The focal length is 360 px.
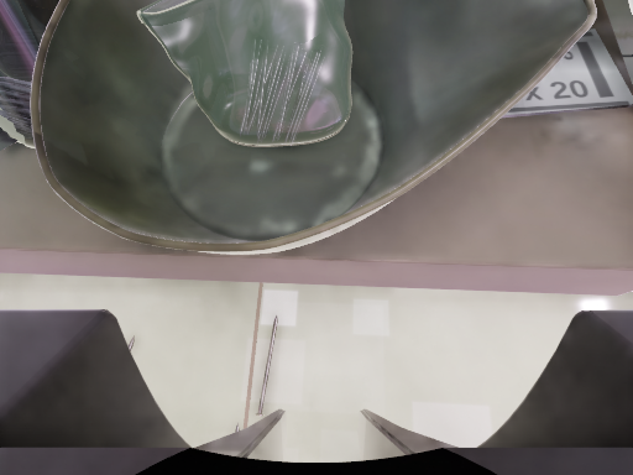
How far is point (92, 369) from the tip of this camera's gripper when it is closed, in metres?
0.12

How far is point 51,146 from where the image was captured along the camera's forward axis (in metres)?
0.19

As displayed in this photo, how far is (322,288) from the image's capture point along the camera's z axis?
0.30 m

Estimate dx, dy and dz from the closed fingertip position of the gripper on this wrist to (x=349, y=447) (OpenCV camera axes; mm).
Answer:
(21, 87, 134)

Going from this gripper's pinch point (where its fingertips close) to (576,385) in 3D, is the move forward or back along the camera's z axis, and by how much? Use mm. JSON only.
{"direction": "back", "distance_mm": 100}

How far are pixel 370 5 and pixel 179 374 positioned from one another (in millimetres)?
311

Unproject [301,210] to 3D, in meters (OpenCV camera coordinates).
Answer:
(-0.011, -0.018, 0.251)

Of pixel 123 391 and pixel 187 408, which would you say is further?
pixel 187 408

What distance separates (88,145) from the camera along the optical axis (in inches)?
8.57

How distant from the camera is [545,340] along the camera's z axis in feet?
0.92

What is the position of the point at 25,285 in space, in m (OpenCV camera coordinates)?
(-0.256, 0.042, 0.319)

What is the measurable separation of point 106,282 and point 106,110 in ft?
0.49

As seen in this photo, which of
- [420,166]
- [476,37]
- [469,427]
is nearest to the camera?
[420,166]

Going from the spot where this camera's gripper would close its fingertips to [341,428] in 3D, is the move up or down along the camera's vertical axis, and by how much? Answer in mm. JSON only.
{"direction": "down", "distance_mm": 76}

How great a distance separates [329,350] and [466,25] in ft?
0.80

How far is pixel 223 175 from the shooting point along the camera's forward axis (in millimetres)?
265

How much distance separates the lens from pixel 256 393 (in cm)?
27.7

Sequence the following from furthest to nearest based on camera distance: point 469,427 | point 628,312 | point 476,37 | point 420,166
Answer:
point 469,427
point 476,37
point 420,166
point 628,312

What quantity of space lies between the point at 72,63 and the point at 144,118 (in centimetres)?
5.3

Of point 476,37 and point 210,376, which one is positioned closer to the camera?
point 476,37

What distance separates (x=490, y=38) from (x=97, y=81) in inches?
9.92

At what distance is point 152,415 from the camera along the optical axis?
0.03 m

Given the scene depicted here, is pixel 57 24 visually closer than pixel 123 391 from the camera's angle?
No

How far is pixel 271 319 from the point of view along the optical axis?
0.30m

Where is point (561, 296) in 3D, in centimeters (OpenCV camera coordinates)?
(19.7, 4.7, 29.2)

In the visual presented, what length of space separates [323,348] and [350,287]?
0.176ft

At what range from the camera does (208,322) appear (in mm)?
299
